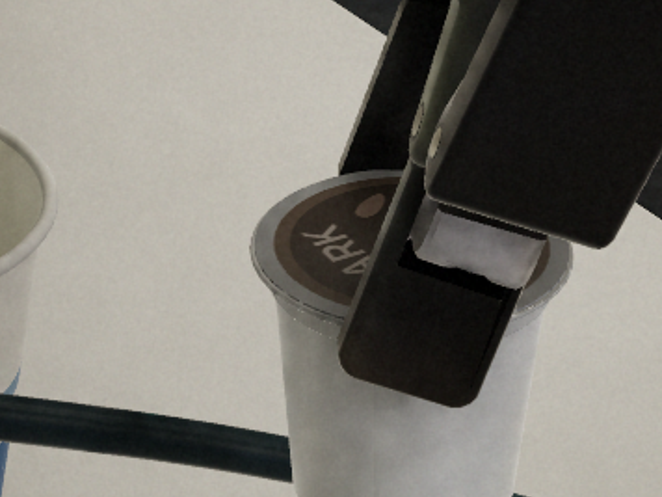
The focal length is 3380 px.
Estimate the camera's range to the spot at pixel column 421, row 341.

About 50.0 cm

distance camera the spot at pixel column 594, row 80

About 44.2 cm

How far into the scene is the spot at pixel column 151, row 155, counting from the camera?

About 91.3 cm

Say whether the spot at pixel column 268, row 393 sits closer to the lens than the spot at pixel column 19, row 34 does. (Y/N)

Y

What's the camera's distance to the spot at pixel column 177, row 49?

About 96.8 cm

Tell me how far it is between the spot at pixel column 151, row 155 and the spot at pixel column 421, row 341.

About 41.9 cm

